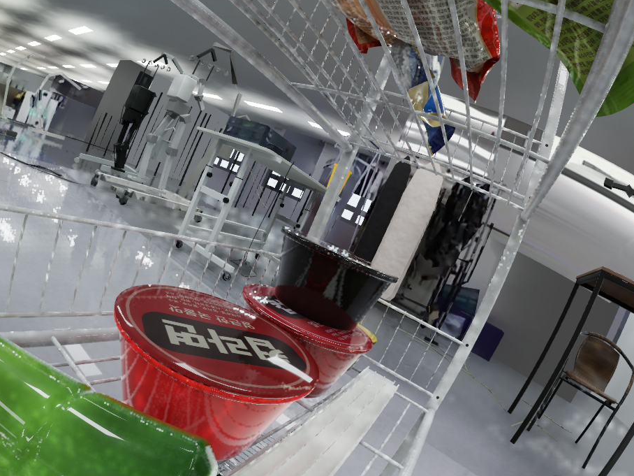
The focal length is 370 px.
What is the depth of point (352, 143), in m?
0.469
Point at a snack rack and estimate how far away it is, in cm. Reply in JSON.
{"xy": [540, 183], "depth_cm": 24.2}
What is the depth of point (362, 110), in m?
0.473
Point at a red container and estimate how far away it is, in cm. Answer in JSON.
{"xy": [197, 376], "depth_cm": 15.7}
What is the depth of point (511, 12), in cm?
12.0
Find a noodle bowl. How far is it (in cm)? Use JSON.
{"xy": [341, 274], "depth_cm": 30.4}
